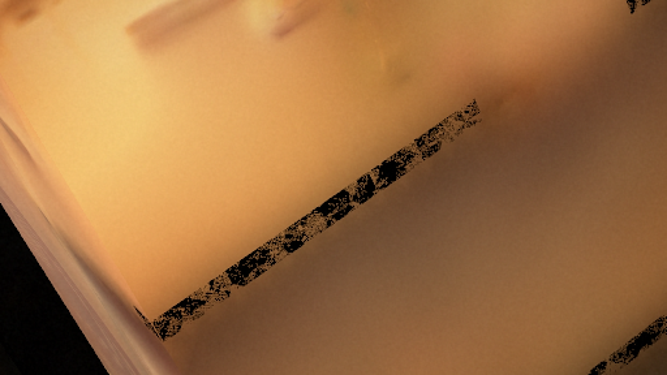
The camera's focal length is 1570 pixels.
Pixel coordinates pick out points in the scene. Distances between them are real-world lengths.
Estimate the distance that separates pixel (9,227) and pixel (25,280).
roughly 8 cm
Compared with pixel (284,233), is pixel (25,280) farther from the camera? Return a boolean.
true
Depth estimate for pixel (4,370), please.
roughly 261 cm
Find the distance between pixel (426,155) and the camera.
roughly 159 cm
